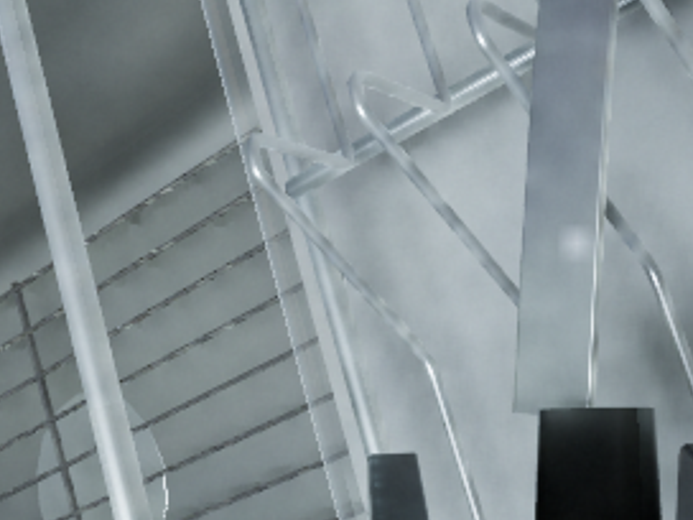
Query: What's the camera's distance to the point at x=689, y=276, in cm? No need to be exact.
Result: 21 centimeters
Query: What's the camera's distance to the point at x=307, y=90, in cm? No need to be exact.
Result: 27 centimeters
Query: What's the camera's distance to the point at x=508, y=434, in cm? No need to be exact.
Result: 23 centimeters
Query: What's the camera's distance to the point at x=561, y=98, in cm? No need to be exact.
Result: 17 centimeters
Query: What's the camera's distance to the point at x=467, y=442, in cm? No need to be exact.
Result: 24 centimeters
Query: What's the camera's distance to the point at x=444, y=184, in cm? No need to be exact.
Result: 24 centimeters
